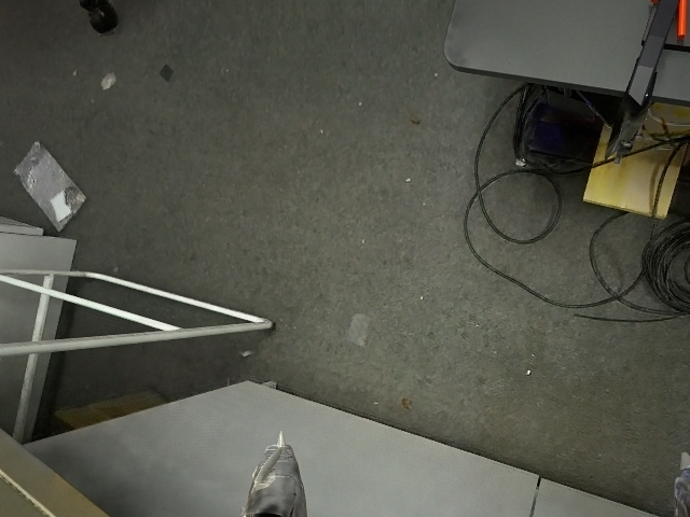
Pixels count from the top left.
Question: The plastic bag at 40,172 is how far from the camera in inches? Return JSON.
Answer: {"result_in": 67.7}

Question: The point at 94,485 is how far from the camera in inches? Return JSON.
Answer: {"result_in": 28.9}

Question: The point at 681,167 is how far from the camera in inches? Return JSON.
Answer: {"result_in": 43.1}

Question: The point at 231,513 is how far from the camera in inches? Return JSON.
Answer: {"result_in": 29.1}

